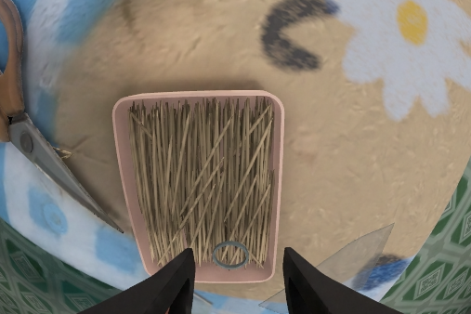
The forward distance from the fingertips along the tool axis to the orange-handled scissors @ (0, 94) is 2.0cm.
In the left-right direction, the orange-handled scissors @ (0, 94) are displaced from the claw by 16.0cm left.
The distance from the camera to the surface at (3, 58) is 10.0cm.
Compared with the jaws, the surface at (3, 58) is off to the left.
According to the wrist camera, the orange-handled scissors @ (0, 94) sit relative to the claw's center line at 8.7cm up.
